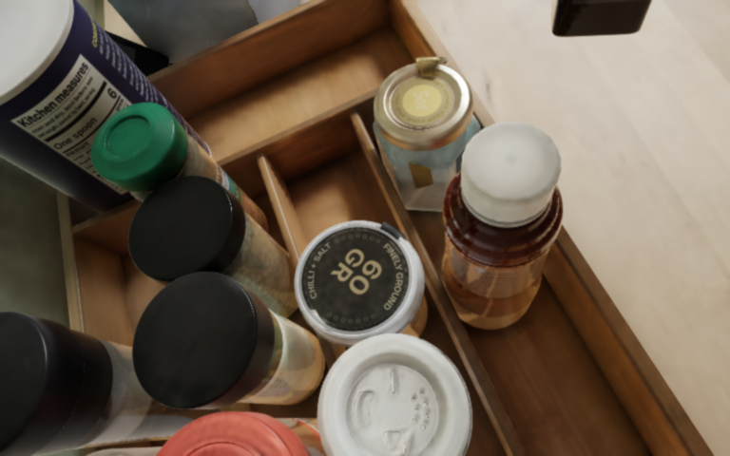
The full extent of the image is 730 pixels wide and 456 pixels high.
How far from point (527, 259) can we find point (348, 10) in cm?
25.1

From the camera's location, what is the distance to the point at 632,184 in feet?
0.925

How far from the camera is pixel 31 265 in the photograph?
274mm

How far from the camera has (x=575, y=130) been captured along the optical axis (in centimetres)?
30.3

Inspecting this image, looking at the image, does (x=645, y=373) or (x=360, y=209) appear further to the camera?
(x=360, y=209)

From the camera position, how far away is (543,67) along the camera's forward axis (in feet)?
1.070

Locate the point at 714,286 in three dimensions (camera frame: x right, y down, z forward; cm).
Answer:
(19.3, 3.2, 25.2)

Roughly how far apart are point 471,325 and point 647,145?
6.46 inches

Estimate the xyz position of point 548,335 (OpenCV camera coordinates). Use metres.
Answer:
(0.101, 0.059, 0.250)

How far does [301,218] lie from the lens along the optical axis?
12.03 inches

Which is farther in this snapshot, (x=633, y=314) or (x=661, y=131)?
(x=661, y=131)

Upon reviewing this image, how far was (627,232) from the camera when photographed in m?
0.272

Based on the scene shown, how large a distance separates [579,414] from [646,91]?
0.214m

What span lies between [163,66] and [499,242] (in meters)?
0.343

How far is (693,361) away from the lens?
0.788 feet

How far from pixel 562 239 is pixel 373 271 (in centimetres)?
10.0

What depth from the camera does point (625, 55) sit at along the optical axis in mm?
317

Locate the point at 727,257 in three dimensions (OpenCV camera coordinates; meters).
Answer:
(0.203, 0.017, 0.256)

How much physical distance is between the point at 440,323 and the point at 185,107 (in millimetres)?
249

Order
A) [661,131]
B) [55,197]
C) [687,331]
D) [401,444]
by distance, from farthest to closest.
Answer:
[55,197] > [661,131] > [687,331] > [401,444]

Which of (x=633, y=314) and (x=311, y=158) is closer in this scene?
(x=633, y=314)

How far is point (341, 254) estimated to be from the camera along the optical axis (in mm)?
196

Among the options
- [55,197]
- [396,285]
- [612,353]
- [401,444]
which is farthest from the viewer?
[55,197]
